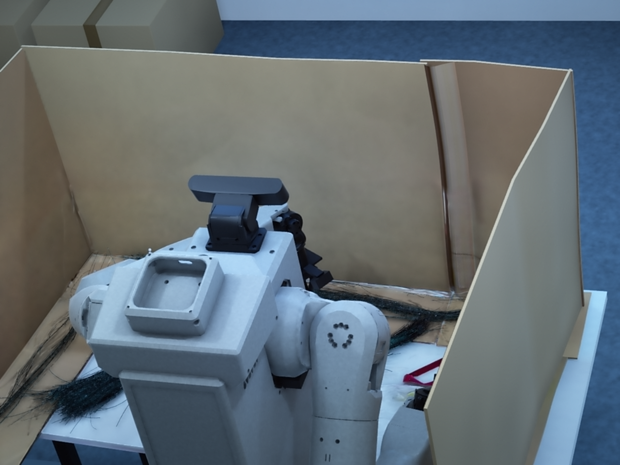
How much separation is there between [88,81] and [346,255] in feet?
2.350

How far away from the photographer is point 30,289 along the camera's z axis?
3.668 meters

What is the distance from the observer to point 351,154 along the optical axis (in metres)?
3.424

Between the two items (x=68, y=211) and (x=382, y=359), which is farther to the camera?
(x=68, y=211)

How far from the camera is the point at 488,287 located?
2.727 metres

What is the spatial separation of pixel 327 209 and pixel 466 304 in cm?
98.2

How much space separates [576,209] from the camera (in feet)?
10.800

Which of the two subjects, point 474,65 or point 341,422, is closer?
point 341,422

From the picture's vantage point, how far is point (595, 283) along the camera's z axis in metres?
4.643

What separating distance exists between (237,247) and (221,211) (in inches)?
2.68

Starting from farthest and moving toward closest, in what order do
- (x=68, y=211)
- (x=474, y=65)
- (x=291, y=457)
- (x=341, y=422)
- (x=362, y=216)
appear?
(x=68, y=211), (x=362, y=216), (x=474, y=65), (x=291, y=457), (x=341, y=422)

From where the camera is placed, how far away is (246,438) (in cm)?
254.6

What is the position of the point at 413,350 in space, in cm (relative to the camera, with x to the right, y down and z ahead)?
(23.0, 26.2, 343.5)

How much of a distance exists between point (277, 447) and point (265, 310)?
1.067 feet

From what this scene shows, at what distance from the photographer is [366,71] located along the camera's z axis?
3.270 m

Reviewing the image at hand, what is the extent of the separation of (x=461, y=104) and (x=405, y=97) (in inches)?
4.68

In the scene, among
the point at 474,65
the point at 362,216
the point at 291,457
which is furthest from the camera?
the point at 362,216

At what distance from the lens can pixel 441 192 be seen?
3.405 m

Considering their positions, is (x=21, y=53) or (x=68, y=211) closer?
(x=21, y=53)

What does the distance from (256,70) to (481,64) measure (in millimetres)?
503

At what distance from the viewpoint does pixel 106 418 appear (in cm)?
343.5

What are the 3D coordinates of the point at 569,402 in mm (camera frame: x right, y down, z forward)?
(540, 354, 3230)

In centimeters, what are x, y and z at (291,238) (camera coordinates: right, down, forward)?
(-3.2, 1.1, 270.7)
